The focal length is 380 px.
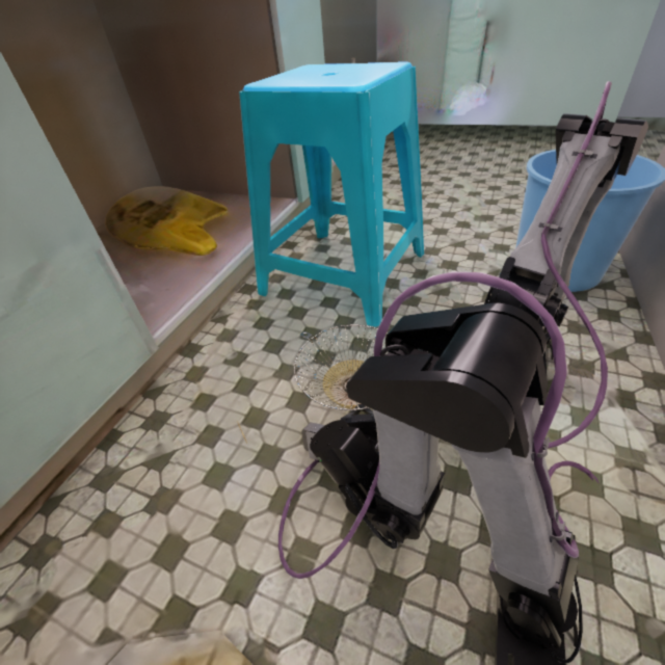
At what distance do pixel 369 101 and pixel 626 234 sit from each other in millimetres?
637

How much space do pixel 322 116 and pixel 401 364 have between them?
0.58m

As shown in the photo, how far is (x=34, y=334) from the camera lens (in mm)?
536

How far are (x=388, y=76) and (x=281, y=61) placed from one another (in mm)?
451

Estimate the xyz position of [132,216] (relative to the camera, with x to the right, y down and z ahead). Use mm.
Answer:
(-571, -331, 1090)

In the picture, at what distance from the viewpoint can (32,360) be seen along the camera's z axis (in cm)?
54.0

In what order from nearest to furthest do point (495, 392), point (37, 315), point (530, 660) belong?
point (495, 392) < point (530, 660) < point (37, 315)

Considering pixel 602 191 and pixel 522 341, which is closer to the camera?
pixel 522 341

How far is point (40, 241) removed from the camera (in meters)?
0.52

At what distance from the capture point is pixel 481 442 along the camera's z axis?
0.25m

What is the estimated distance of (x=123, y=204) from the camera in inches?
45.34

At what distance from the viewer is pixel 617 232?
81.5 cm

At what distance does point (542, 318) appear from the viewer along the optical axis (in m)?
0.24

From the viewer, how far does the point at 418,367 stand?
263 mm

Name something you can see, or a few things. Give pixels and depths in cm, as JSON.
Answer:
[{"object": "yellow plastic bag", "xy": [158, 228], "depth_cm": 104.2}, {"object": "blue plastic stool", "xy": [367, 96], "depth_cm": 63.9}]

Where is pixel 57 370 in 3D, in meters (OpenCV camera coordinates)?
(-0.415, 0.057, 0.577)

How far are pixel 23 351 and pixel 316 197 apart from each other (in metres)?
0.82

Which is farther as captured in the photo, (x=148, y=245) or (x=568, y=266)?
(x=148, y=245)
